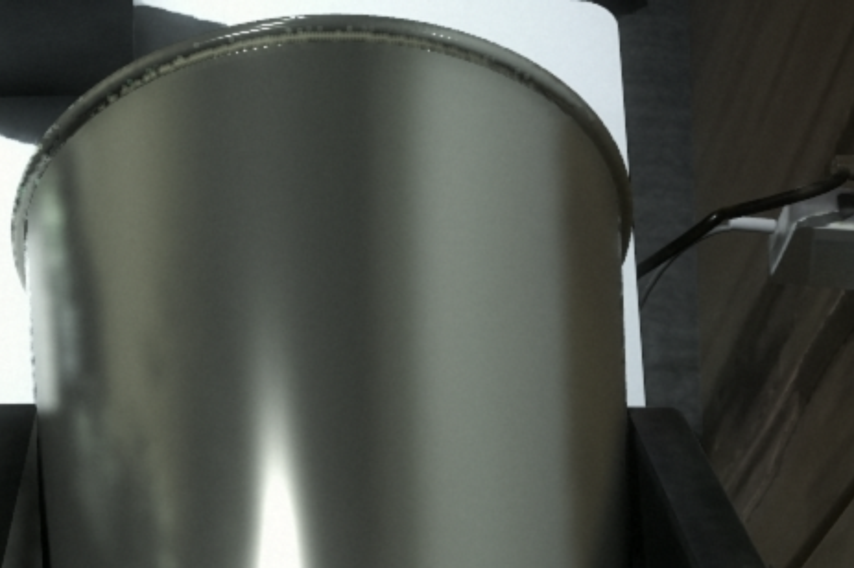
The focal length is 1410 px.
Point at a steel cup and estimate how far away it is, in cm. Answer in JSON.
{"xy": [417, 441], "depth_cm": 12.0}
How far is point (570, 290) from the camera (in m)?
0.137
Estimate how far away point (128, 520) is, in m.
0.124
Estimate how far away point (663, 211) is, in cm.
128.5
